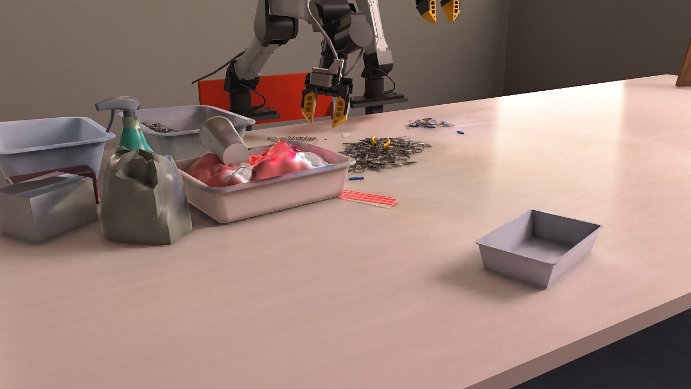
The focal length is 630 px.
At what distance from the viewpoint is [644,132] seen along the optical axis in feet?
5.42

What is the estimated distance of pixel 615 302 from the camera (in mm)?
789

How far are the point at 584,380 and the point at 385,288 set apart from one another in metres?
1.28

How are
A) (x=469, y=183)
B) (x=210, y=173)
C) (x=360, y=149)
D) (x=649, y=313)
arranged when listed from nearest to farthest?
(x=649, y=313) < (x=210, y=173) < (x=469, y=183) < (x=360, y=149)

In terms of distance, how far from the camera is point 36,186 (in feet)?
3.35

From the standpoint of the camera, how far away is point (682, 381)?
1.85 m

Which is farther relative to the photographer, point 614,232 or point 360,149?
point 360,149

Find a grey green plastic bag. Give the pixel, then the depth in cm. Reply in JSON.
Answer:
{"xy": [132, 194], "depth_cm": 95.6}

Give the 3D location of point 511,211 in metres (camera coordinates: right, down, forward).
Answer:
(0.290, 0.030, 1.103)

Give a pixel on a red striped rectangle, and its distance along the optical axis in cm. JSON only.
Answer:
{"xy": [371, 198], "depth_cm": 117.6}

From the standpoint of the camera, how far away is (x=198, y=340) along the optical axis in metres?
0.72

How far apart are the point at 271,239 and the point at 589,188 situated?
0.63 metres

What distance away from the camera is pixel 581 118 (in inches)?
71.85

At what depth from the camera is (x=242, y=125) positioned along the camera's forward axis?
1.35 metres

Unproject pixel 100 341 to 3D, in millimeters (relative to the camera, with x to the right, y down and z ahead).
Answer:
(-279, 167, 718)

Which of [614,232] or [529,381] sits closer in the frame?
[614,232]

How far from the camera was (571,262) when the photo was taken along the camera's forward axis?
0.87 metres

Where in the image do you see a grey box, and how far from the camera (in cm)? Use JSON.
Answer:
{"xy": [35, 219], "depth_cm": 97.9}

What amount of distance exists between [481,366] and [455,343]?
0.05 m

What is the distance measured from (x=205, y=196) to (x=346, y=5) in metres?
0.54
